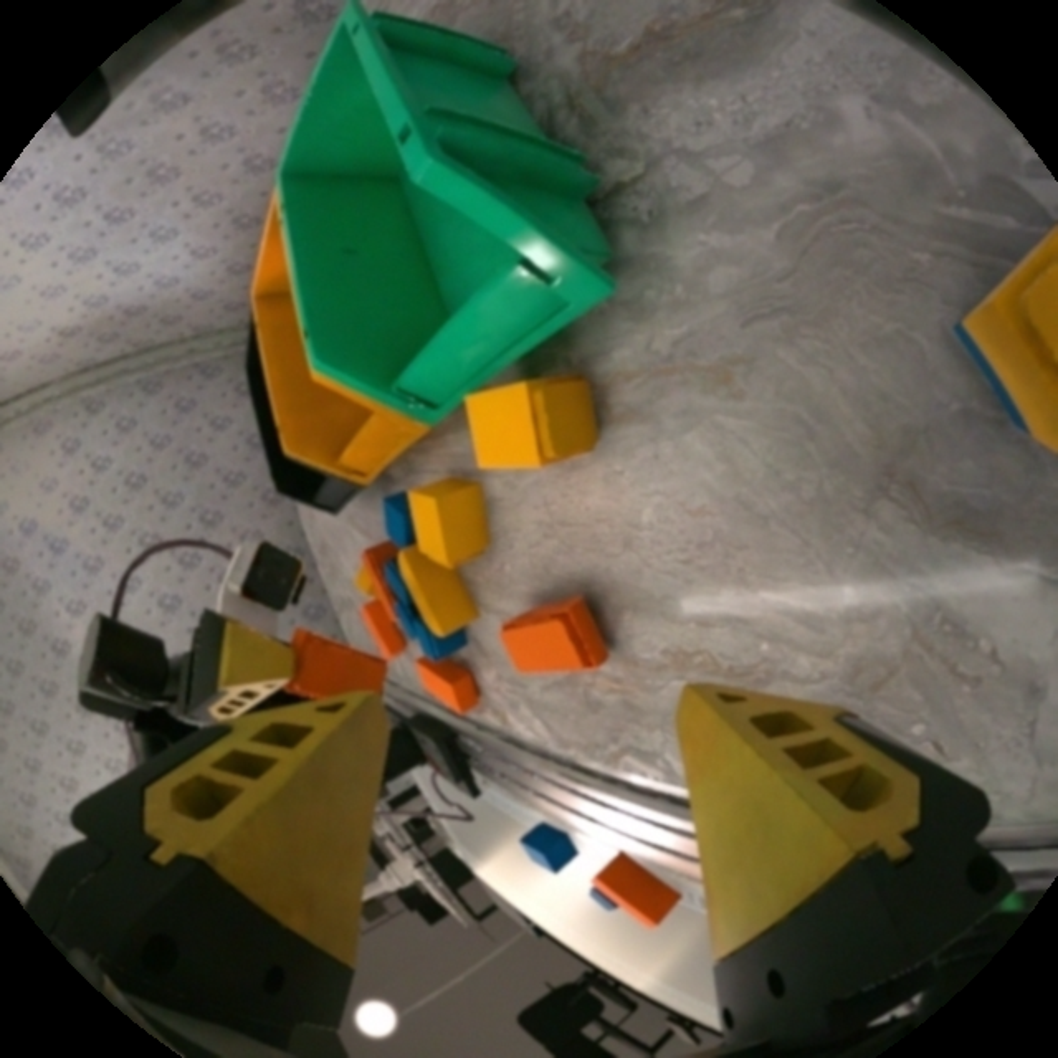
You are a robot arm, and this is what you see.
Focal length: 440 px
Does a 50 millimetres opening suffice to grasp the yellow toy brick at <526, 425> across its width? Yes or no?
Yes
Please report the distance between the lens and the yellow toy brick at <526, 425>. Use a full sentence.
The yellow toy brick at <526, 425> is at a depth of 154 millimetres.
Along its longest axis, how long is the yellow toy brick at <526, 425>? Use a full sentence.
Measured end to end, the yellow toy brick at <526, 425> is approximately 50 millimetres.
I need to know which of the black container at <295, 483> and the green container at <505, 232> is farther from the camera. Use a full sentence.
In terms of distance to the camera, between the black container at <295, 483> and the green container at <505, 232> the larger belongs to the black container.
